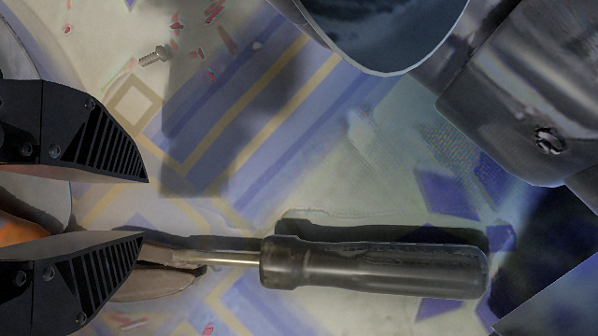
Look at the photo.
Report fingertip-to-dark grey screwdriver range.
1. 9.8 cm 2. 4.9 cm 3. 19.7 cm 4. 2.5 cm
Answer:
1.
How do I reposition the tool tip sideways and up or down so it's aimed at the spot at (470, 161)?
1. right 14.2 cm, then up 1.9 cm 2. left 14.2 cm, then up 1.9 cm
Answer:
1.
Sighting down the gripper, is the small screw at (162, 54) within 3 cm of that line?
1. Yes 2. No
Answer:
2.
